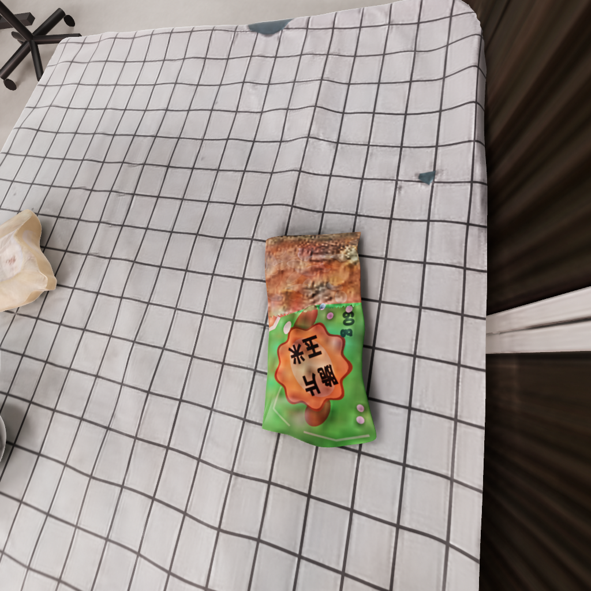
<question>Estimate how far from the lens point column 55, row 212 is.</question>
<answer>roughly 0.371 m</answer>
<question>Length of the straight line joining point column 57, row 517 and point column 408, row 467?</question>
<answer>roughly 0.359 m</answer>
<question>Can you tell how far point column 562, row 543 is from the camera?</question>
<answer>roughly 0.202 m</answer>
